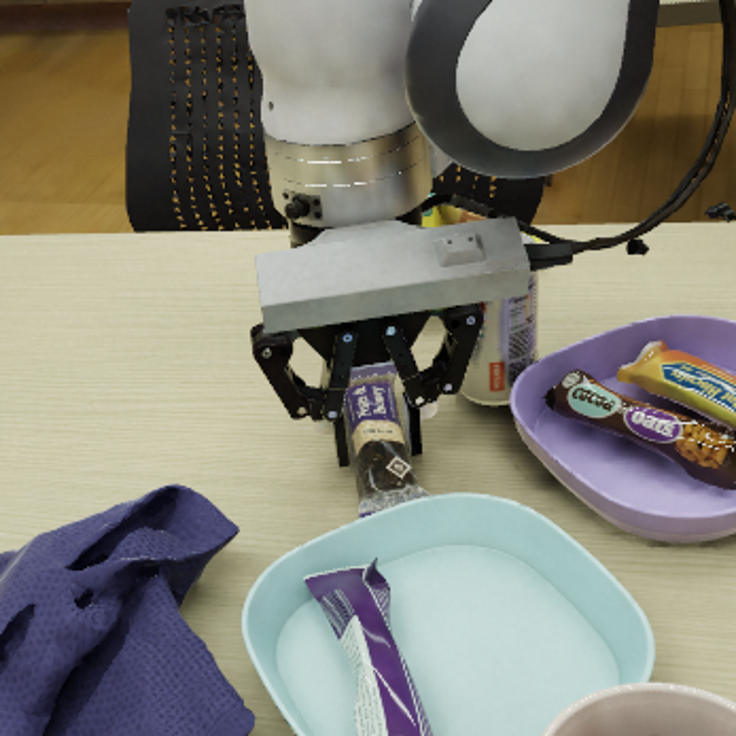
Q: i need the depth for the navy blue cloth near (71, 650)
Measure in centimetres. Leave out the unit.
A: 56.4
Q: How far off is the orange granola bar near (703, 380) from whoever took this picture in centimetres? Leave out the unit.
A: 74.2
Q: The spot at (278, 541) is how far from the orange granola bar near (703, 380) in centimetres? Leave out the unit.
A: 27.9
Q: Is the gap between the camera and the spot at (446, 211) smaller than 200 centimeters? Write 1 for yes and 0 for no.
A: 1
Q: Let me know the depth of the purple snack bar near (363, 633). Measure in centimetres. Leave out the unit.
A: 57.5
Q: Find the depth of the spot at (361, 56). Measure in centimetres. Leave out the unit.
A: 57.0
